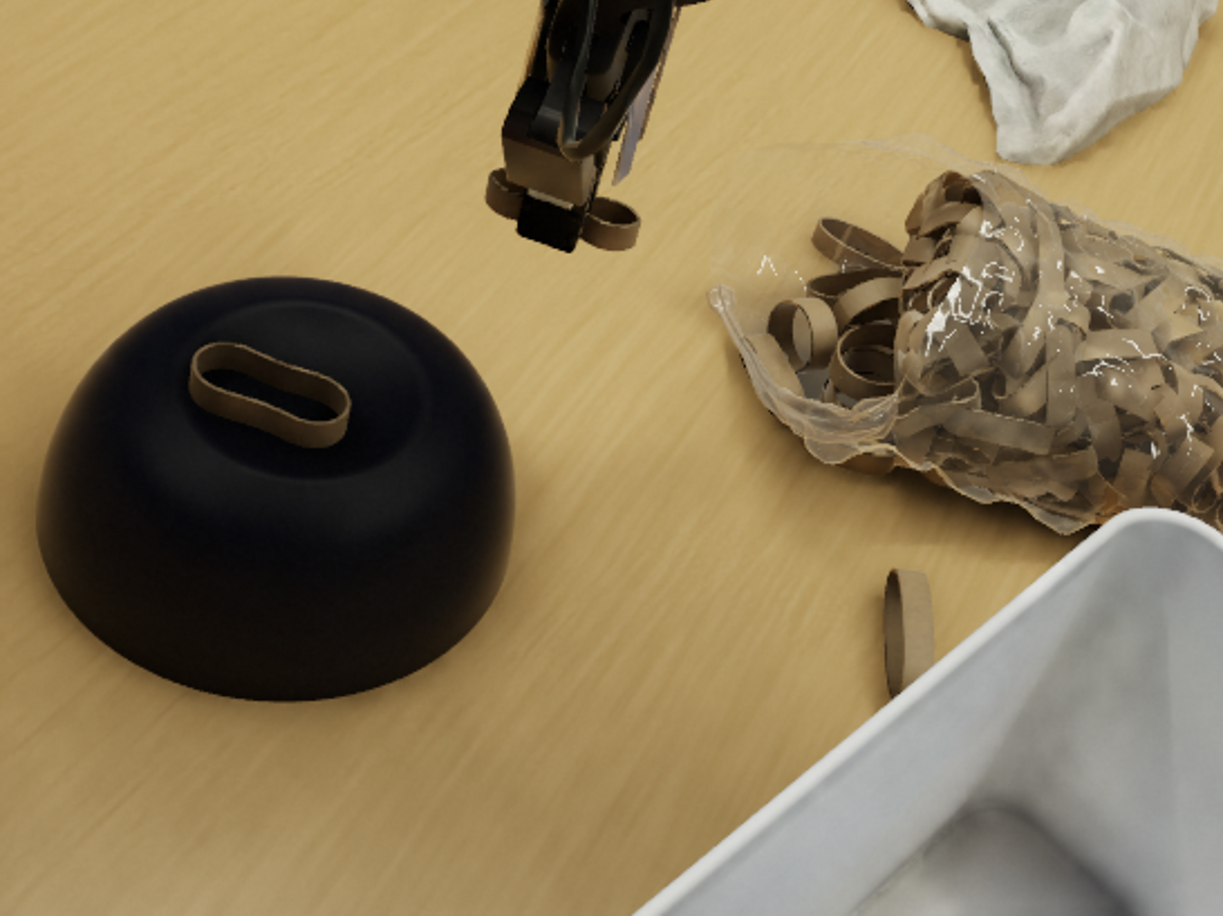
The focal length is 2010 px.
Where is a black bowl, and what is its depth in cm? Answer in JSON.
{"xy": [211, 608], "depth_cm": 66.0}
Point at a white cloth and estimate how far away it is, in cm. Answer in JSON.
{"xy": [1112, 7], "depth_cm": 107.8}
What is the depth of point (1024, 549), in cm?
84.0
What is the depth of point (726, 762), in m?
0.72
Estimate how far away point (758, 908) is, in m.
0.57
